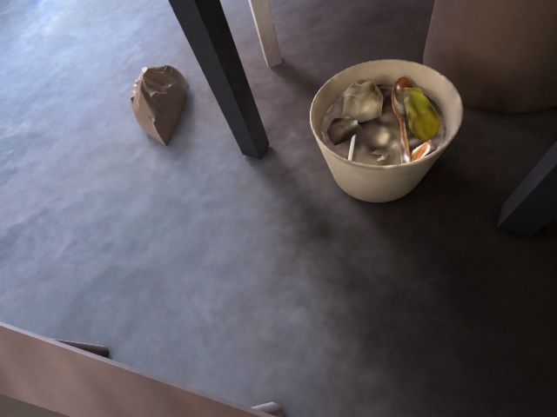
How far is the spoon at (401, 111) from me, looking through this camera?
49.5 centimetres
How far is the spot at pixel (532, 91) from me, looking through this camera?
52.7 centimetres
How far is the pale beige chunk at (366, 101) from me, looking through this camera?
49.1 centimetres
How far is the dark food scrap at (343, 125) from me, looking through this camera?
49.4 centimetres
How far is the yellow peelings at (427, 119) from me, looking through this camera?
46.1 centimetres
How far is the bag at (148, 105) from me, looking through this camera?
68.2 centimetres
Could you estimate how far the waste bin at (442, 89) is from the camera?
47.2 centimetres
Judging by depth only, is the spot at pixel (499, 47) nearer to the viewer than the spot at pixel (546, 220)?
no
